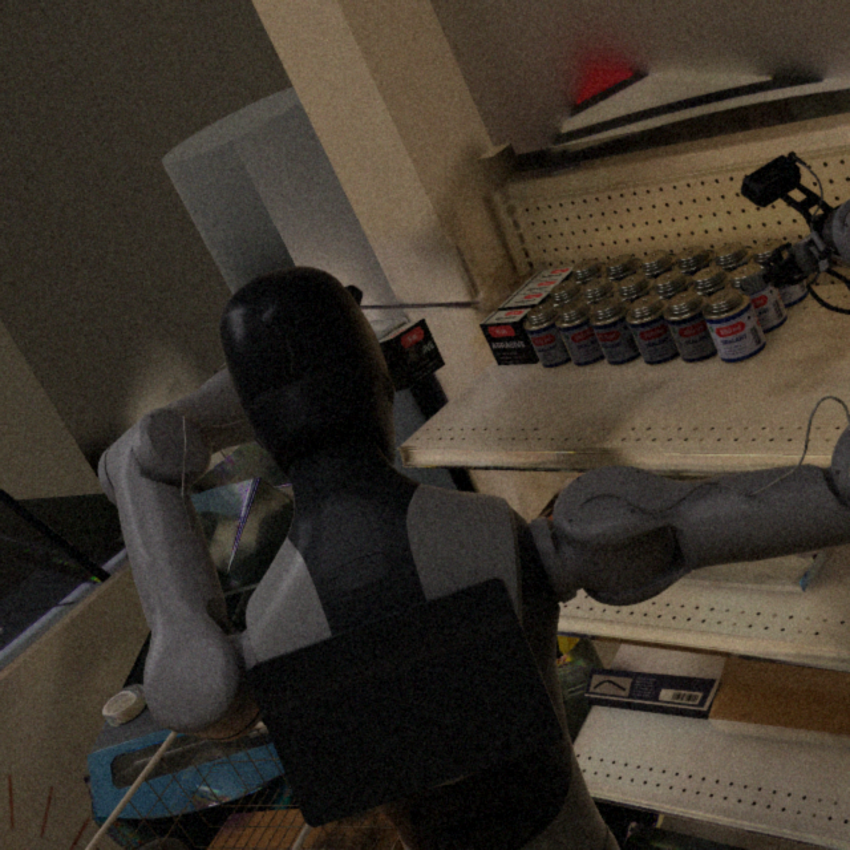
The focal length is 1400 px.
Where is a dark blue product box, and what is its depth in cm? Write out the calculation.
Location: (608, 683)
Opposite edges: (649, 711), (653, 673)
Apparent span = sqrt((653 - 649)**2 + (711 - 673)**2) = 38 px
Physical span ~ 6.6 cm
Depth = focal length * physical span / apparent span = 1400 * 6.6 / 38 = 243.2 cm
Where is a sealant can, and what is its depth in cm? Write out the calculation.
Location: (741, 322)
Opposite edges: (727, 309), (747, 361)
Apparent span = sqrt((747 - 727)**2 + (361 - 309)**2) = 56 px
Physical span ~ 7.9 cm
Depth = focal length * physical span / apparent span = 1400 * 7.9 / 56 = 197.5 cm
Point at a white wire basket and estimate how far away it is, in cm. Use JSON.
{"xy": [105, 825], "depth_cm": 210.9}
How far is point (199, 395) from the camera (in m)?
1.763
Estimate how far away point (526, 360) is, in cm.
226.4
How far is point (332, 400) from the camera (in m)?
1.411
